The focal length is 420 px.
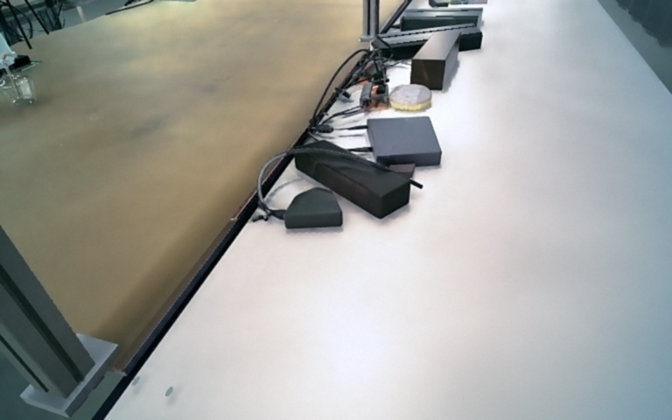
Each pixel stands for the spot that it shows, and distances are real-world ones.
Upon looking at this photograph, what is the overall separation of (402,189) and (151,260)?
14.57 inches

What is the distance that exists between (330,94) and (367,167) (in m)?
0.388

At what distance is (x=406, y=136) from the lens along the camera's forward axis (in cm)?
77.7

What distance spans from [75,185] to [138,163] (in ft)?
0.355

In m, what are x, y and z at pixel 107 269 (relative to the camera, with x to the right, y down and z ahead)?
(-0.303, 0.079, 0.555)

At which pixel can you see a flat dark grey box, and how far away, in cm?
[388,141], 76.6 cm

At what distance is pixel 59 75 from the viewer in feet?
3.804

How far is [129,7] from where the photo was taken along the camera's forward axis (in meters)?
1.791

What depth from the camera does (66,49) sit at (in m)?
1.354

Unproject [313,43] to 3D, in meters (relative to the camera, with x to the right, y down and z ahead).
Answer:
(-0.070, -0.523, 1.314)

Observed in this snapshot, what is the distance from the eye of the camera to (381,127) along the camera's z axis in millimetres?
811

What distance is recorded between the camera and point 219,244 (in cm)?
59.1

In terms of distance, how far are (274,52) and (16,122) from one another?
680 mm

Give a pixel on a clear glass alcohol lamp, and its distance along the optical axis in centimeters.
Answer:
[24,95], 98.1 centimeters

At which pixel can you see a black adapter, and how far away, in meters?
[311, 206], 0.618 meters

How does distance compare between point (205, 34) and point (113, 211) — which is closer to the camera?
point (113, 211)

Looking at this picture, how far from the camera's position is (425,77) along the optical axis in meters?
1.002

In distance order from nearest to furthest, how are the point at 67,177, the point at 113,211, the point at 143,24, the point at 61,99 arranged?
the point at 113,211
the point at 67,177
the point at 61,99
the point at 143,24

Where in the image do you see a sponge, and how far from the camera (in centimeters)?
(404, 101), 91.7 centimeters

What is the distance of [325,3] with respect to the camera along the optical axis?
1739mm

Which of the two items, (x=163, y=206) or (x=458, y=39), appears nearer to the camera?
(x=163, y=206)
